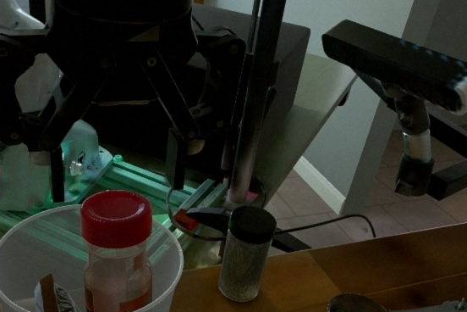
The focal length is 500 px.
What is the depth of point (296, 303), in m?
0.510
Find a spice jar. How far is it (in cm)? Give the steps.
Pixel: (246, 272)
Edges: (221, 262), (263, 272)
Size in the image = √((263 - 221)² + (272 - 262)²) = 43 px
Physical size ≈ 4.3 cm
Depth = focal length × physical size / size in the image = 500 × 4.3 / 43 = 50.0 cm
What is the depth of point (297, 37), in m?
1.038
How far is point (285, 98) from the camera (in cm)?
105.1
